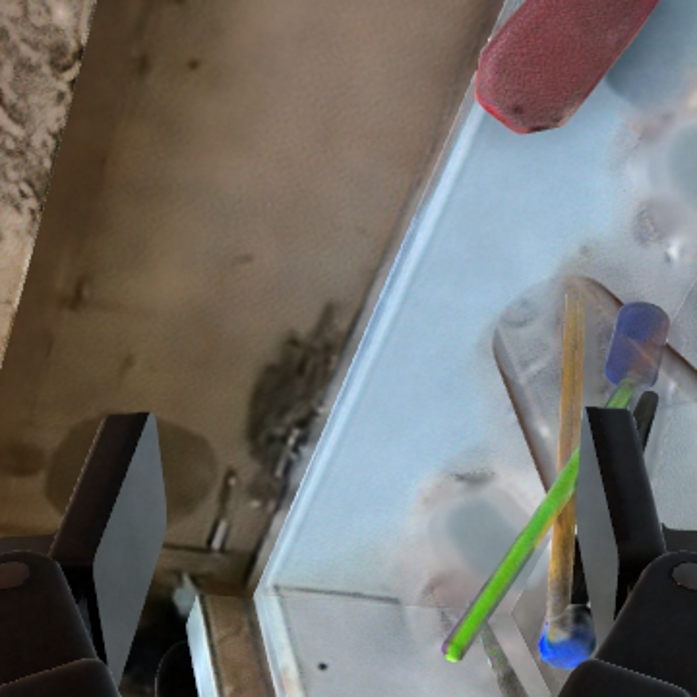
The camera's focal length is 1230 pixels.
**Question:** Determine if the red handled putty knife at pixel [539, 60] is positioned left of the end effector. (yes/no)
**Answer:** no

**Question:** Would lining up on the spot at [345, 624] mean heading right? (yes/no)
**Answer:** no

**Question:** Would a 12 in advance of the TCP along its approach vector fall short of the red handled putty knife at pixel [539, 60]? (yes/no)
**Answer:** no

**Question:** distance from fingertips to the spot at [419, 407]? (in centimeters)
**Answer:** 26.2

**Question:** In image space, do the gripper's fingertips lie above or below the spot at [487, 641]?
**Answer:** above

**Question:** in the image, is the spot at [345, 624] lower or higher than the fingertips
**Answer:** lower

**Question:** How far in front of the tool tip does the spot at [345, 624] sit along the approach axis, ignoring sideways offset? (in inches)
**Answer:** 8.5

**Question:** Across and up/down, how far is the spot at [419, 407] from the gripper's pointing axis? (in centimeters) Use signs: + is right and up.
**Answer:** [0.6, -13.0]

